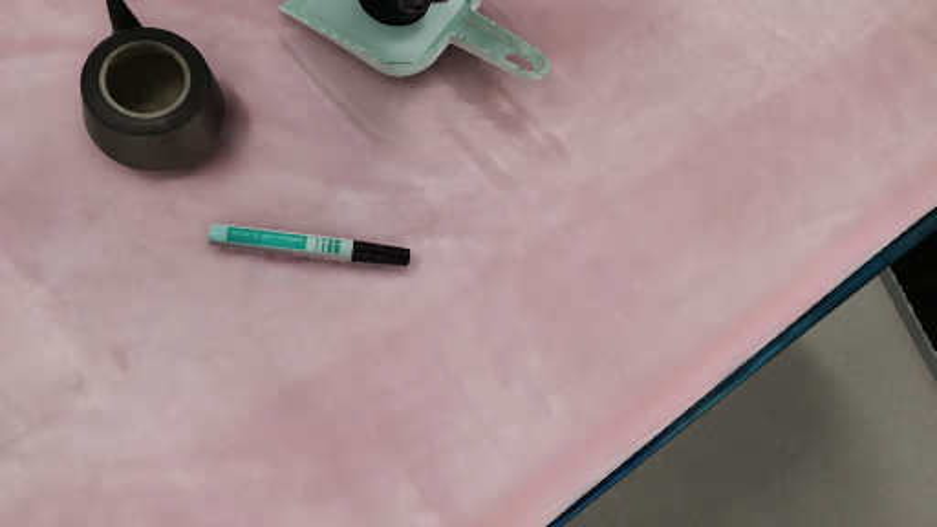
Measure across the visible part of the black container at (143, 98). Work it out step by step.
Actual size ~ 9.9 cm
Edges: (109, 157), (181, 36)
Size in the image = sqrt((181 - 109)**2 + (157 - 36)**2) = 141 px
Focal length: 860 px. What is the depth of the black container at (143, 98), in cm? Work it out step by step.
Depth = focal length * actual size / size in the image = 860 * 9.9 / 141 = 60.4 cm
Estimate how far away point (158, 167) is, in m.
0.615
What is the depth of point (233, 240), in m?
0.611
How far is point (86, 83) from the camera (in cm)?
58.2
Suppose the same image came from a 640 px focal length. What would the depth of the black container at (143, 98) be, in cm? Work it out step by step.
Depth = focal length * actual size / size in the image = 640 * 9.9 / 141 = 44.9 cm
